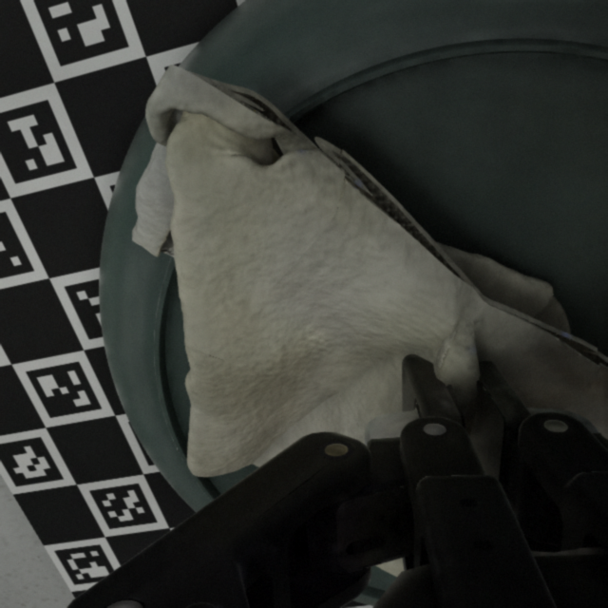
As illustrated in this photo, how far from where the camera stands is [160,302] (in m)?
0.200

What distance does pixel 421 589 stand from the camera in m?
0.091

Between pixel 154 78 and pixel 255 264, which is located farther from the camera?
pixel 154 78

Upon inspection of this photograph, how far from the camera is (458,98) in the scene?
16.9 cm

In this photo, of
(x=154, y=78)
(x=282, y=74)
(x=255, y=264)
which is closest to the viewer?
(x=255, y=264)

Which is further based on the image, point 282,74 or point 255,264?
point 282,74

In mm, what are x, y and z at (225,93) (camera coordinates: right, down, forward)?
(-15, -42, 139)

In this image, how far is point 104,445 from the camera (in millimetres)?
277

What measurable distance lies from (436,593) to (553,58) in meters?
0.128

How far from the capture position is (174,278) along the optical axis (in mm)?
200

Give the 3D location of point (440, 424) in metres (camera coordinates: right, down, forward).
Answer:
(0.024, 0.022, 0.126)

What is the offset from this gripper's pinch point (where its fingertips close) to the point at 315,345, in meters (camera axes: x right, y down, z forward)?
(-0.031, -0.011, 0.003)

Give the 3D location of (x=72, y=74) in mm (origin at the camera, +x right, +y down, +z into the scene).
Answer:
(-69, -68, 209)

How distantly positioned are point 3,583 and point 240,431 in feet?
0.817

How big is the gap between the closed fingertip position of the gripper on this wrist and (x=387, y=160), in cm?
5.9

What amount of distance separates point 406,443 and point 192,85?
0.259 ft

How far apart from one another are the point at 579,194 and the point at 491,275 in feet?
0.098

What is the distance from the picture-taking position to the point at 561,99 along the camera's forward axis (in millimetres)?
168

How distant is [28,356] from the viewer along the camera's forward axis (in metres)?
0.260

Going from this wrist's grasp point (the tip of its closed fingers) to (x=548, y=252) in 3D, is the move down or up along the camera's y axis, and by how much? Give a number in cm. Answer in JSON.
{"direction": "up", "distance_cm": 3.5}

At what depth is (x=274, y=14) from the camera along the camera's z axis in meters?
0.176

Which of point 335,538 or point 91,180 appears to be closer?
point 335,538

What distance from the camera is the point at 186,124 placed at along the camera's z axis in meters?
0.136

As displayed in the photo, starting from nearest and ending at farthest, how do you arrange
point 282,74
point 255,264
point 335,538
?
point 335,538, point 255,264, point 282,74

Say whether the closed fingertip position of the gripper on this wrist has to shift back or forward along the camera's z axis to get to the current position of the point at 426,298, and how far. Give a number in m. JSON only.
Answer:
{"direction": "back", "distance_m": 0.019}

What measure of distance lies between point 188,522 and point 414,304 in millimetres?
74

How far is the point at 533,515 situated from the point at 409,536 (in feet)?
0.076
